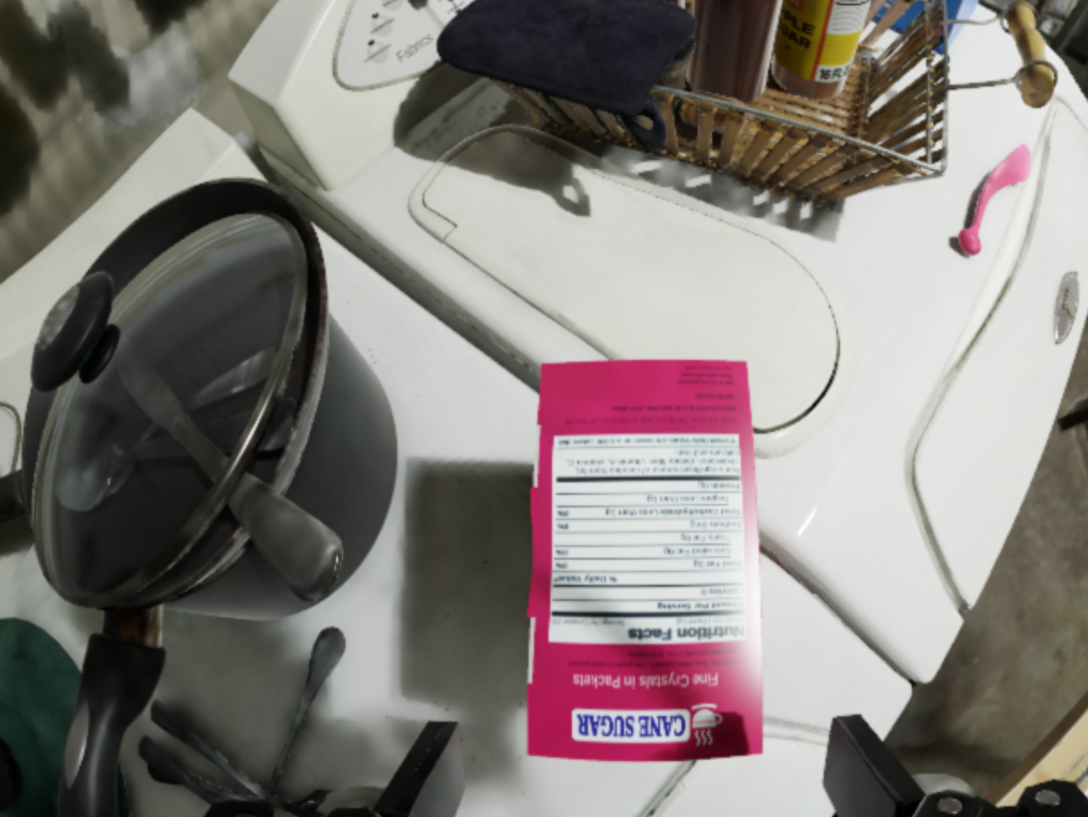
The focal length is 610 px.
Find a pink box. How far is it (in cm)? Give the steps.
Position in the image: (605, 520)
Endpoints: (532, 561), (760, 561)
Apparent size = 760 − 532 = 228 px
Physical size ≈ 6.7 cm
Depth = focal length × physical size / apparent size = 610 × 6.7 / 228 = 17.9 cm
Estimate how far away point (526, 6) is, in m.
0.366
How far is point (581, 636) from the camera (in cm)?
16.1
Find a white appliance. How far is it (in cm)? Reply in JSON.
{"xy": [986, 483], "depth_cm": 36.9}
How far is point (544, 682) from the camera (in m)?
0.156
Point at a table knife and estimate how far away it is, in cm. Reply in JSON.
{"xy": [279, 519], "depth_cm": 15.7}
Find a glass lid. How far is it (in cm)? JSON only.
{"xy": [150, 396], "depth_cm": 16.7}
